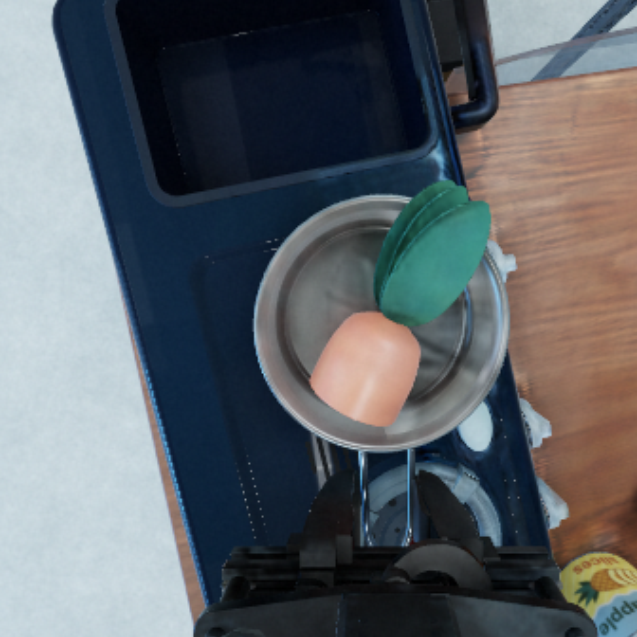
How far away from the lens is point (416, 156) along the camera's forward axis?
0.186 meters

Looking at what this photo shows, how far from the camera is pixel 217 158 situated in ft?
0.745

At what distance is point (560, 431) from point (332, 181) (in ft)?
0.673

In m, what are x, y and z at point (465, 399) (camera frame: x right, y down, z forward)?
(0.062, 0.031, 0.156)

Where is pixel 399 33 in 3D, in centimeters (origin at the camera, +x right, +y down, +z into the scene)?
(4.4, -14.5, 19.1)

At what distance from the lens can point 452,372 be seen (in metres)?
0.178

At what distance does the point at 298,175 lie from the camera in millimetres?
189

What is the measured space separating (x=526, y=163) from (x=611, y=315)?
0.360ft

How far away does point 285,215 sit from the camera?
0.630 feet

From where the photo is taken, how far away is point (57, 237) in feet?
3.089

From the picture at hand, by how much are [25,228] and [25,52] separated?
36.8 centimetres

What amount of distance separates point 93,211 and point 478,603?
3.349 ft

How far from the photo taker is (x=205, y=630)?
4.37 inches

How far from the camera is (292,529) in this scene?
207mm

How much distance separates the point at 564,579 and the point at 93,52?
1.246ft

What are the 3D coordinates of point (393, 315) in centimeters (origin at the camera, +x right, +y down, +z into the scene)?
(3.2, -0.2, 15.0)

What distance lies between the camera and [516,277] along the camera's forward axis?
23.1 cm
